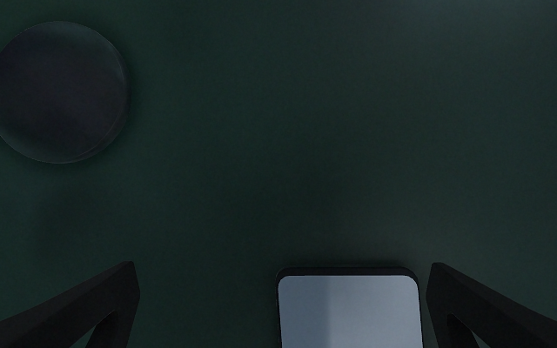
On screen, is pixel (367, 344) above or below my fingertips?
below
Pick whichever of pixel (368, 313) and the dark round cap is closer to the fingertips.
pixel (368, 313)
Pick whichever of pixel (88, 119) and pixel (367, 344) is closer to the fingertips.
pixel (367, 344)
